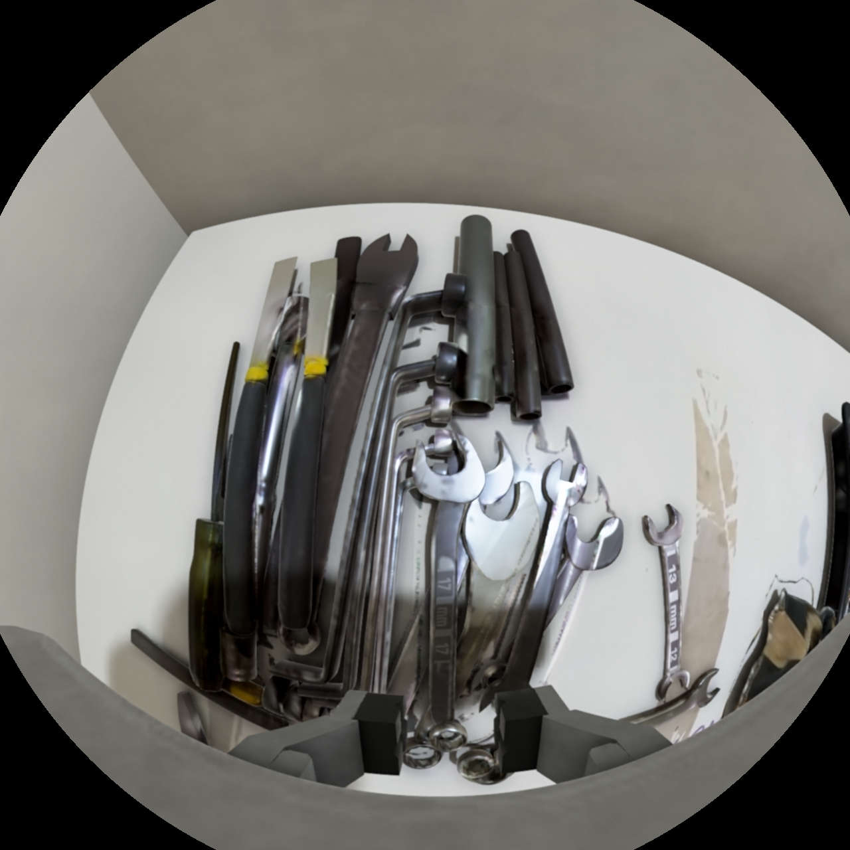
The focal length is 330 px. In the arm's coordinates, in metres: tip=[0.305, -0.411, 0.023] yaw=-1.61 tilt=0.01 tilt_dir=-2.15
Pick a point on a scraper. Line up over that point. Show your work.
Scraper: pixel (309, 404)
Spot straight below the gripper: (448, 623)
Error right in the image: about -0.074 m
Error up in the image: about 0.119 m
Image right, in the arm's axes = (cos(yaw), sin(yaw)) = (cos(-1.61), sin(-1.61)) = (-0.039, -0.999)
Image up, in the arm's axes = (-sin(yaw), cos(yaw)) = (0.999, -0.039)
Move = error right * image right + error up * image up = -0.074 * (-0.039, -0.999) + 0.119 * (0.999, -0.039) = (0.122, 0.069) m
Goal = tip + move = (0.305, -0.411) + (0.122, 0.069) = (0.427, -0.342) m
Distance to move = sqrt(0.122^2 + 0.069^2) = 0.140 m
Lined up already (within 0.02 m)? 0.140 >= 0.02, so no
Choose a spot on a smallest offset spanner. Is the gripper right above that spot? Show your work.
Smallest offset spanner: pixel (407, 484)
Spot straight below the gripper: (448, 623)
Error right in the image: about -0.021 m
Error up in the image: about 0.076 m
Image right, in the arm's axes = (cos(yaw), sin(yaw)) = (cos(-1.61), sin(-1.61)) = (-0.039, -0.999)
Image up, in the arm's axes = (-sin(yaw), cos(yaw)) = (0.999, -0.039)
Move = error right * image right + error up * image up = -0.021 * (-0.039, -0.999) + 0.076 * (0.999, -0.039) = (0.077, 0.018) m
Goal = tip + move = (0.305, -0.411) + (0.077, 0.018) = (0.382, -0.393) m
Distance to move = sqrt(0.077^2 + 0.018^2) = 0.079 m
Lined up (within 0.02 m)? 0.079 >= 0.02, so no
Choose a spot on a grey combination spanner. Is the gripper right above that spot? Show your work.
Grey combination spanner: pixel (447, 523)
Spot straight below the gripper: (448, 623)
Error right in the image: about 0.001 m
Error up in the image: about 0.054 m
Image right, in the arm's axes = (cos(yaw), sin(yaw)) = (cos(-1.61), sin(-1.61)) = (-0.039, -0.999)
Image up, in the arm's axes = (-sin(yaw), cos(yaw)) = (0.999, -0.039)
Move = error right * image right + error up * image up = 0.001 * (-0.039, -0.999) + 0.054 * (0.999, -0.039) = (0.054, -0.003) m
Goal = tip + move = (0.305, -0.411) + (0.054, -0.003) = (0.359, -0.414) m
Distance to move = sqrt(0.054^2 + (-0.003)^2) = 0.054 m
Lined up (within 0.02 m)? 0.054 >= 0.02, so no
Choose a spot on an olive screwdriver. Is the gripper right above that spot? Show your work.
Olive screwdriver: pixel (199, 639)
Spot straight below the gripper: (448, 623)
Error right in the image: about -0.150 m
Error up in the image: about -0.027 m
Image right, in the arm's axes = (cos(yaw), sin(yaw)) = (cos(-1.61), sin(-1.61)) = (-0.039, -0.999)
Image up, in the arm's axes = (-sin(yaw), cos(yaw)) = (0.999, -0.039)
Move = error right * image right + error up * image up = -0.150 * (-0.039, -0.999) + (-0.027) * (0.999, -0.039) = (-0.021, 0.151) m
Goal = tip + move = (0.305, -0.411) + (-0.021, 0.151) = (0.284, -0.260) m
Distance to move = sqrt((-0.021)^2 + 0.151^2) = 0.152 m
Lined up (within 0.02 m)? 0.152 >= 0.02, so no
